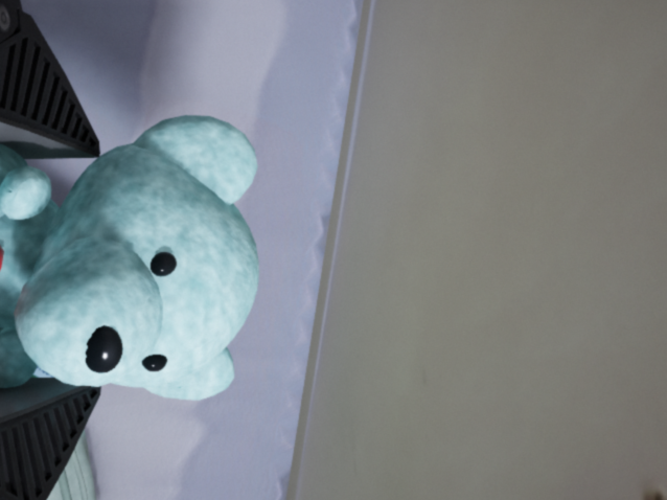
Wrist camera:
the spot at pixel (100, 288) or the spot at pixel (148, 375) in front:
the spot at pixel (100, 288)
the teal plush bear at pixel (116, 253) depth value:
166 millimetres
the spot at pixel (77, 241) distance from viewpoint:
171 millimetres
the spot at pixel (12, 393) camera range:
176 millimetres
